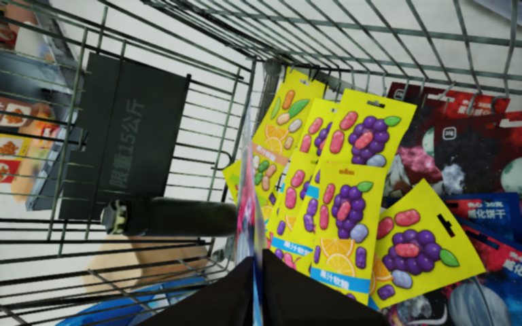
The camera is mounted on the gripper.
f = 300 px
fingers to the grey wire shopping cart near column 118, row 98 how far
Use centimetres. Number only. 44
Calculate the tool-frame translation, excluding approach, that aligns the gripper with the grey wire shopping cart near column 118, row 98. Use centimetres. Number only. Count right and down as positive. [-22, -5]
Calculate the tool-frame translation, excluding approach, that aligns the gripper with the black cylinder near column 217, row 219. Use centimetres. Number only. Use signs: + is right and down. [-8, 17]
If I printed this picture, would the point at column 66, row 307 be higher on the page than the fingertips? no
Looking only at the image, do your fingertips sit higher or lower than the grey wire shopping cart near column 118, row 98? lower
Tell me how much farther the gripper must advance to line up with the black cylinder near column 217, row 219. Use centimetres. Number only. 39
